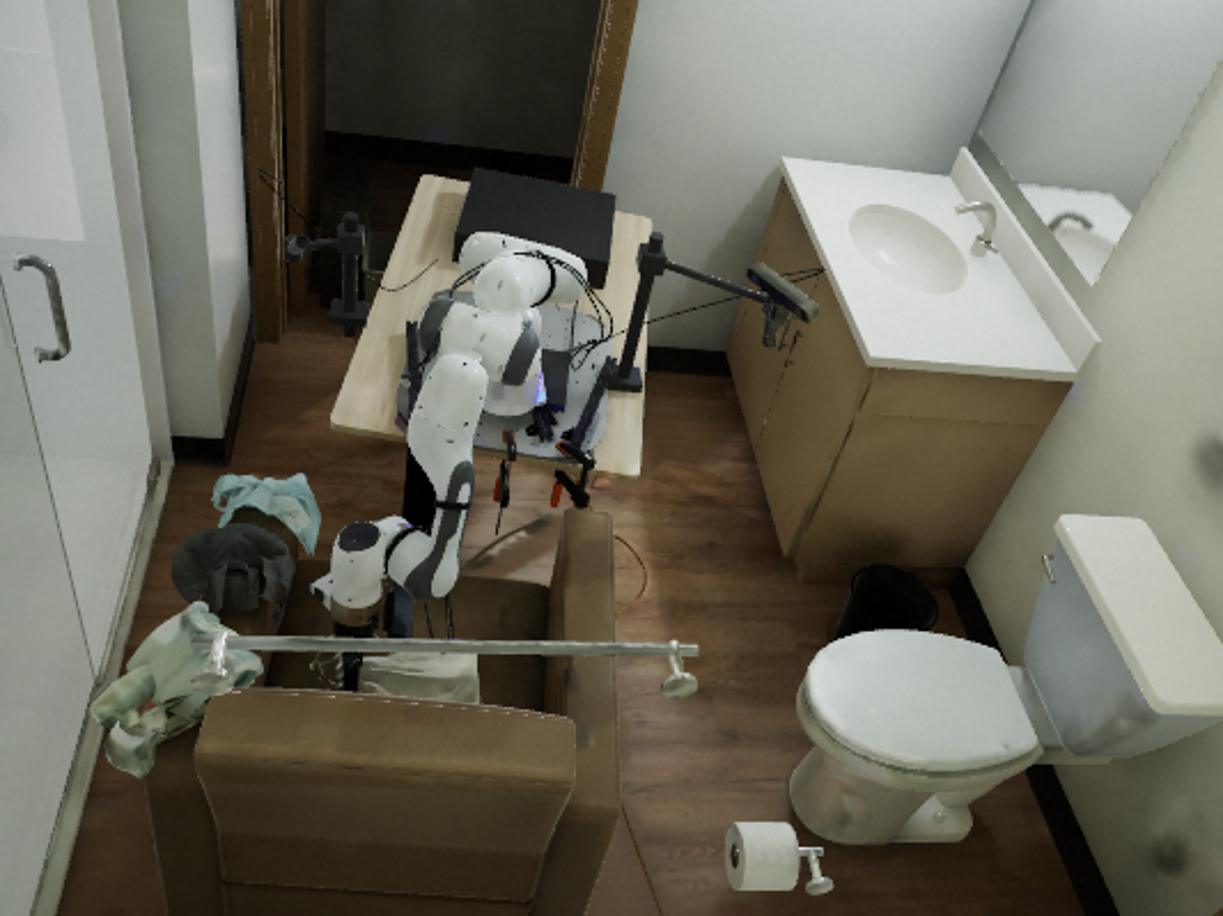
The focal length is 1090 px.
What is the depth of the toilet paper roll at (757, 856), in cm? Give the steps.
Physical size ≈ 14.0 cm
Opposite edges: (725, 856), (798, 856)
Size in pixels = 798 - 725 = 73 px
Distance from the camera = focal length · physical size / size in pixels = 1090 · 14.0 / 73 = 209.0 cm
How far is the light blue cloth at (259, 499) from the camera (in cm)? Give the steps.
Physical size ≈ 21.0 cm
Opposite edges: (216, 486), (320, 519)
Size in pixels = √((320 - 216)² + (519 - 486)²) = 109 px
Distance from the camera = focal length · physical size / size in pixels = 1090 · 21.0 / 109 = 210.0 cm
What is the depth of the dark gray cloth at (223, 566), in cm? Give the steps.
Physical size ≈ 23.0 cm
Opposite edges: (174, 554), (291, 584)
Size in pixels = √((291 - 174)² + (584 - 554)²) = 121 px
Distance from the camera = focal length · physical size / size in pixels = 1090 · 23.0 / 121 = 207.2 cm
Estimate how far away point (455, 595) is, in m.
2.35
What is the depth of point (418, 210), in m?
2.97
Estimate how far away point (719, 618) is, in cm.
308.9
